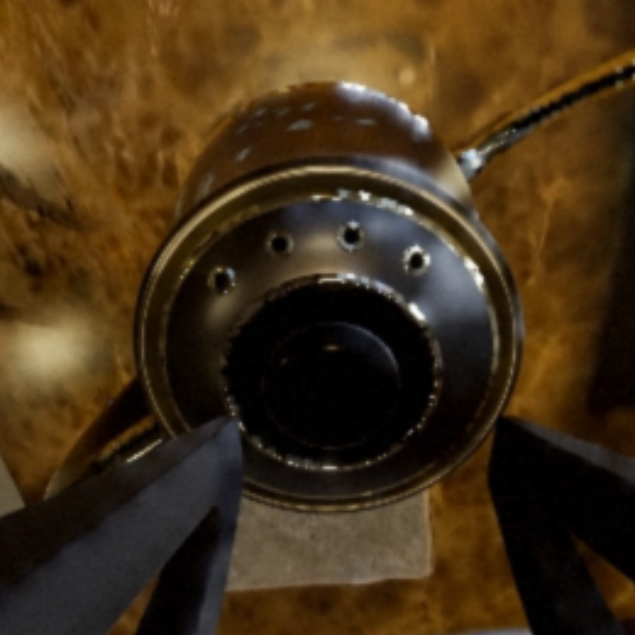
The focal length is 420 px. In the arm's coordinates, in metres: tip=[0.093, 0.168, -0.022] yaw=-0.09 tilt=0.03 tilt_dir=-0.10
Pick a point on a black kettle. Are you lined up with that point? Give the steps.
Black kettle: at (338, 135)
Where the gripper would land: (360, 406)
Gap right in the picture ≈ -0.003 m
Gap up in the picture ≈ 0.054 m
Picture right, in the arm's axes = (cos(yaw), sin(yaw)) = (cos(-0.09), sin(-0.09)) = (0.996, -0.090)
Picture up, in the arm's axes = (-sin(yaw), cos(yaw)) = (0.090, 0.996)
Move = gap right * picture right + gap up * picture up = -0.003 * (0.996, -0.090) + 0.054 * (0.090, 0.996) = (0.002, 0.054) m
Goal = tip + move = (0.093, 0.168) + (0.002, 0.054) = (0.095, 0.222) m
Distance to move = sqrt(0.002^2 + 0.054^2) = 0.054 m
Lined up (within 0.02 m)? 0.054 >= 0.02, so no
